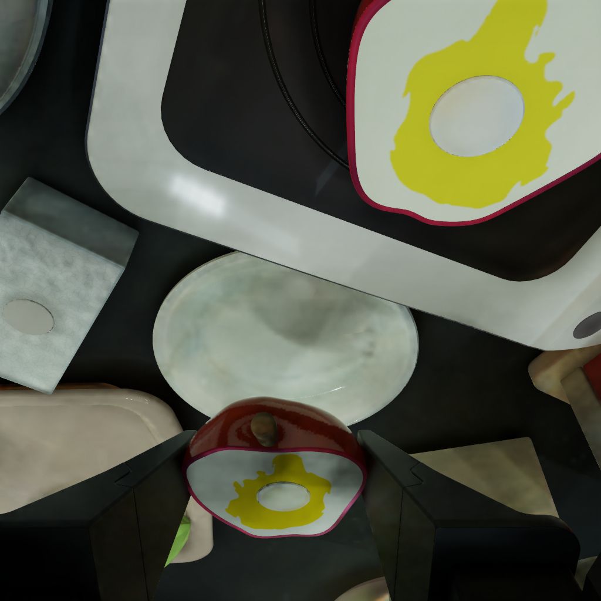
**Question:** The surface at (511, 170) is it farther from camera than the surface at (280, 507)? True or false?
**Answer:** False.

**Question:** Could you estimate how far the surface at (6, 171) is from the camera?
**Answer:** It's roughly 7 inches from the lens.

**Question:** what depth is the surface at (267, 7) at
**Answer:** Looks like 4 inches.

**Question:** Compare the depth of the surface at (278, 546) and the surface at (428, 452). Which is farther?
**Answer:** The surface at (278, 546) is the more distant one.

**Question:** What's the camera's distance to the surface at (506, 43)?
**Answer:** Around 3 inches.

